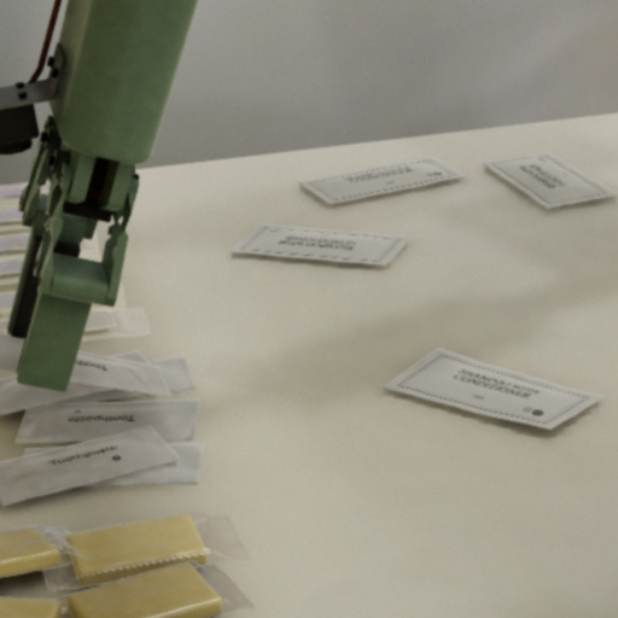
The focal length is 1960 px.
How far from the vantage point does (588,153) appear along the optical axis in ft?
4.096

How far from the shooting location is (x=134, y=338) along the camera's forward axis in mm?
1012

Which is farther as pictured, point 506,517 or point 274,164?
point 274,164

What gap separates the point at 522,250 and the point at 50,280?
357mm

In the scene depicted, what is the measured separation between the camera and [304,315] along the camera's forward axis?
1.028 meters

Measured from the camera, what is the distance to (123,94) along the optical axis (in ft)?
2.661

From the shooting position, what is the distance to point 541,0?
1495mm

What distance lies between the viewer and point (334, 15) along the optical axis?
146.5 cm

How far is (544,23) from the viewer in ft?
4.930

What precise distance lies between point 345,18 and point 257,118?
100mm

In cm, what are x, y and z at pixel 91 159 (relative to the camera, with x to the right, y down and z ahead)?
(-9.2, -6.3, 82.4)

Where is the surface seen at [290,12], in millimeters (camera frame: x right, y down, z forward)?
(-14, -219, 1457)

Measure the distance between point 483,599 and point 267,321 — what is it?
30.0cm

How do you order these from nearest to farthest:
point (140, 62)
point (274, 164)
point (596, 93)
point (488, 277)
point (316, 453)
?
point (140, 62), point (316, 453), point (488, 277), point (274, 164), point (596, 93)

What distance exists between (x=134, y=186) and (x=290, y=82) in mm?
656

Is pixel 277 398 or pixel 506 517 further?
pixel 277 398

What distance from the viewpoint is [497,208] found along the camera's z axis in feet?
3.821
